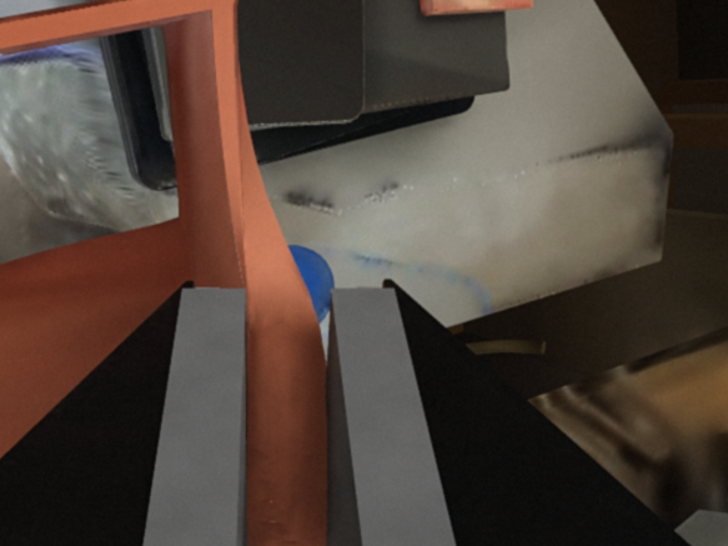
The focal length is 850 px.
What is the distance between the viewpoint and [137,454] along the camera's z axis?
60mm

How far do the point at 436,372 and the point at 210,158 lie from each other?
6.1cm

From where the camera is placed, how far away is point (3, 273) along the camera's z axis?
238mm

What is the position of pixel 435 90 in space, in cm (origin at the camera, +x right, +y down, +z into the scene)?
(3.4, -9.0, 42.8)

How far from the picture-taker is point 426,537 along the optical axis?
55 mm

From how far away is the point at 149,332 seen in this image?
7.3 cm

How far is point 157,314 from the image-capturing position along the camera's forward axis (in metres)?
0.08

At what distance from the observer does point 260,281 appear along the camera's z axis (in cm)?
9.4

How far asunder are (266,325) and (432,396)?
0.090ft

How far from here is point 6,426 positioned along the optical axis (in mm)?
112

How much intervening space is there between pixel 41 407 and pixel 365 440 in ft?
0.24

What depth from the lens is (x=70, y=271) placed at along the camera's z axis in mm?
220

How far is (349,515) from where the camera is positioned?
0.06 m

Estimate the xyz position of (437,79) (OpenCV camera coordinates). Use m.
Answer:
(0.036, -0.096, 0.428)

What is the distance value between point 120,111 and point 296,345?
368 mm

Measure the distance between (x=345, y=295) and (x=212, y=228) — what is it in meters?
0.05

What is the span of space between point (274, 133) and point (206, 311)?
0.36 metres

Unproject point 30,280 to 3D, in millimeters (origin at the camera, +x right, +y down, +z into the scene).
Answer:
(-88, 2, 215)
